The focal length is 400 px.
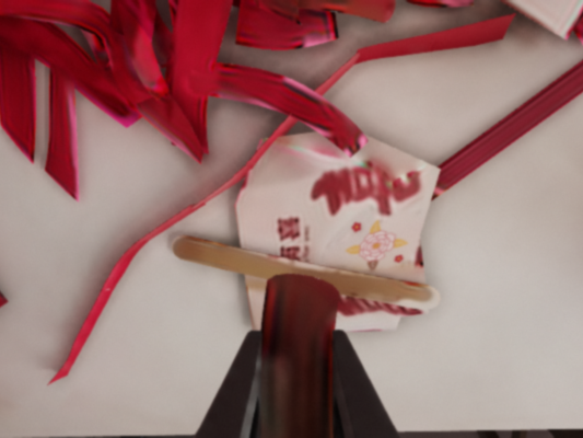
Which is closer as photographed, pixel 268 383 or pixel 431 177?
pixel 268 383

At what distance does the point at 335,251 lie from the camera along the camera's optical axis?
21.6cm

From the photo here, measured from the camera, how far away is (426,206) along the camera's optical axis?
20.2 cm

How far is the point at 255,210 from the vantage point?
216mm

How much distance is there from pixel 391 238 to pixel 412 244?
0.039 ft

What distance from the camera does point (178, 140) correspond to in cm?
20.5

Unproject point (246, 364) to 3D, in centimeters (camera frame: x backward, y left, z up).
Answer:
(-8.7, 1.0, -3.2)

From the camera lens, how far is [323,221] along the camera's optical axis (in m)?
0.212

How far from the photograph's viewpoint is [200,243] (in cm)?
22.1

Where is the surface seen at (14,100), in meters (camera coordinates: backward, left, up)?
(-0.203, 0.140, 0.060)

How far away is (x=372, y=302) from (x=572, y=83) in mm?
153

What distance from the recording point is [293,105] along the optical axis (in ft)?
0.616

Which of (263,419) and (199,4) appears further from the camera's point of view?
(199,4)

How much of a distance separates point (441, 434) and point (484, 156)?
121.5 centimetres

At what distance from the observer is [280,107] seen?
191 mm

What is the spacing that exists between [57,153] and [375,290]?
183 millimetres

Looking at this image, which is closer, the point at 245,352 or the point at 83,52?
the point at 245,352
